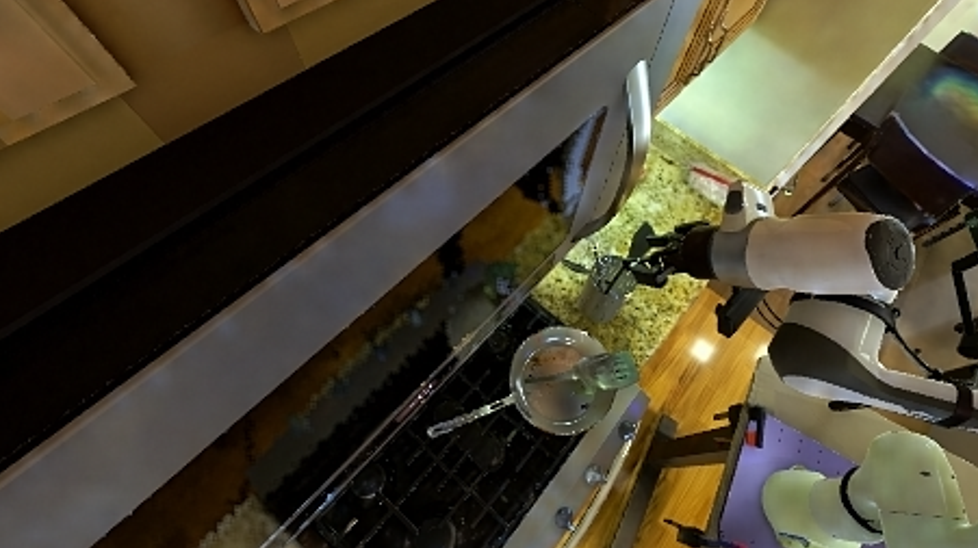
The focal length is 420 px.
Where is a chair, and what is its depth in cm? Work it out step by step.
Position in the image: (903, 176)
Opposite edges: (845, 165), (919, 236)
Size in pixels = √((919 − 845)² + (236 − 165)²) = 103 px
Actual size ≈ 45.9 cm
Depth = focal length × actual size ÷ size in pixels = 420 × 45.9 ÷ 103 = 187.2 cm
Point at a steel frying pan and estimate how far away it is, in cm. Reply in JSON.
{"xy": [562, 406], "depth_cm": 105.1}
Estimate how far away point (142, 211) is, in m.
0.19
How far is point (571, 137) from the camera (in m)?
0.35
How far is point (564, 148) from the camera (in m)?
0.35
